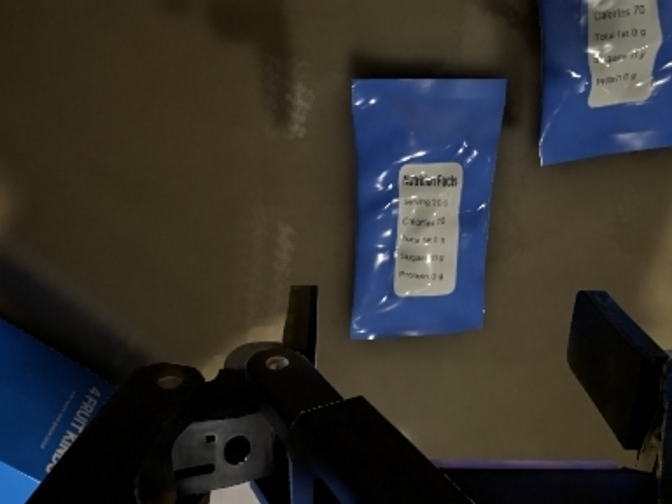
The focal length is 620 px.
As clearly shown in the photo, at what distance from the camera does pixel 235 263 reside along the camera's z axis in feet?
0.73

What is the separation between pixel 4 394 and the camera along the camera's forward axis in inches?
7.91

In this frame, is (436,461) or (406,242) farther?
(406,242)

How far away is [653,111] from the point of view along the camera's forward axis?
198mm

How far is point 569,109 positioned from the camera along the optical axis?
0.20 m

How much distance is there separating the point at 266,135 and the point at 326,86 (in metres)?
0.03

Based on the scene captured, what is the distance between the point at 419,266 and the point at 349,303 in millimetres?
32

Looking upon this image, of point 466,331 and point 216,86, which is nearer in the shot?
point 216,86

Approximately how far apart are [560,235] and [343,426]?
0.15 m

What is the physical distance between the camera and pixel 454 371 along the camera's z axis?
0.777 feet

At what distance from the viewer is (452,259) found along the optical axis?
0.21 metres

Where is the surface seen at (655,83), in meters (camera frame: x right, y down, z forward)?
(0.102, -0.054, 0.194)

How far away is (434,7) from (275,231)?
0.296ft

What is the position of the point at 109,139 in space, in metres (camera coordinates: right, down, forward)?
(-0.074, -0.037, 0.207)

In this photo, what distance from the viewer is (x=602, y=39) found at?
187mm

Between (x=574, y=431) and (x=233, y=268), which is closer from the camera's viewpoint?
(x=233, y=268)

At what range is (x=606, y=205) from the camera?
0.22 meters

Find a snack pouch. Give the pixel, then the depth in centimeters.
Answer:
(419, 125), 19.6 centimeters
